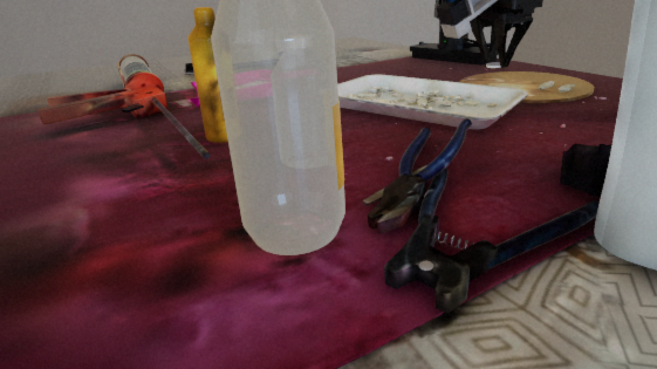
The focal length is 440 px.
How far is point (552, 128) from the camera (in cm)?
52.6
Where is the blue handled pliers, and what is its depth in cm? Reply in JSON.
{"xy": [390, 206], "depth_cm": 33.6}
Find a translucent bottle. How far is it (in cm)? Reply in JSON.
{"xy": [280, 35], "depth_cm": 23.9}
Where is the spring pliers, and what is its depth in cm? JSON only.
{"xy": [429, 264], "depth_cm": 26.2}
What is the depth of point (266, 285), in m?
0.274
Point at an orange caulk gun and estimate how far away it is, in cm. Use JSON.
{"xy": [150, 101], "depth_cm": 63.3}
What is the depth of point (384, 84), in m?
0.725
